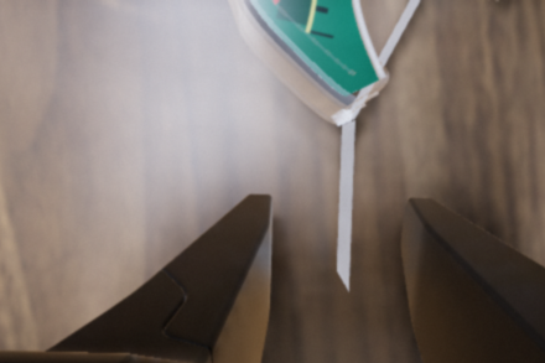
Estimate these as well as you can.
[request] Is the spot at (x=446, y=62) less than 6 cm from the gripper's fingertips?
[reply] yes
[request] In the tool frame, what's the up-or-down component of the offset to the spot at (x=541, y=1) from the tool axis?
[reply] Nudge it 3.3 cm up.
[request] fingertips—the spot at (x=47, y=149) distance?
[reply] Estimated at 5.9 cm.
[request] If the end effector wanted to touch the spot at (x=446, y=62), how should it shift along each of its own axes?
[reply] The gripper should go 2.2 cm right, 2.2 cm up and 2.5 cm forward.
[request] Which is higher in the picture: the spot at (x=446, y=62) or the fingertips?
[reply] In the picture, the spot at (x=446, y=62) appears higher than the fingertips.
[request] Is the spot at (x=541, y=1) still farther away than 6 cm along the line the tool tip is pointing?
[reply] no
